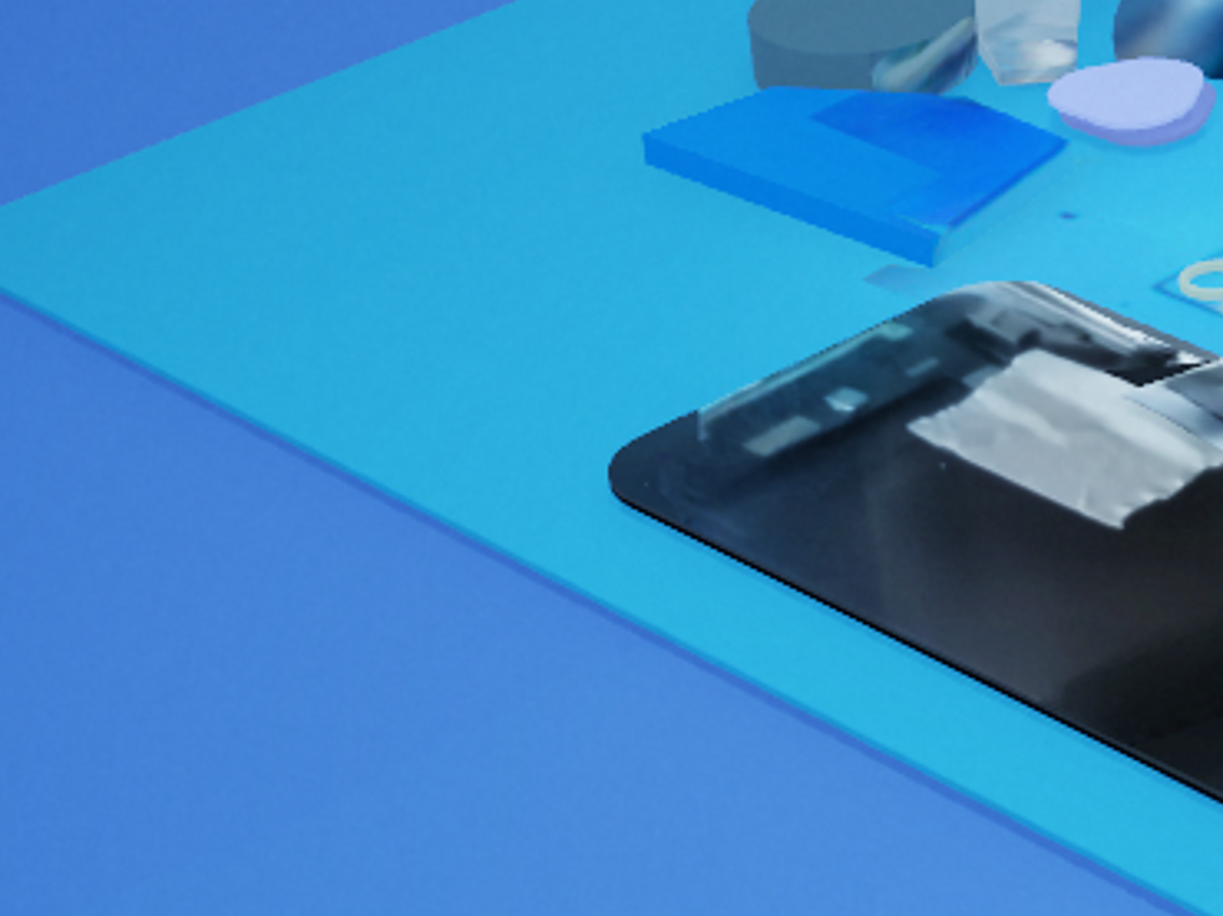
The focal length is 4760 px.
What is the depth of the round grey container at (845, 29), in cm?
70.4
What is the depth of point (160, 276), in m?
0.669
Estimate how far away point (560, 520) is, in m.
0.601
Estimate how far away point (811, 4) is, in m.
0.709
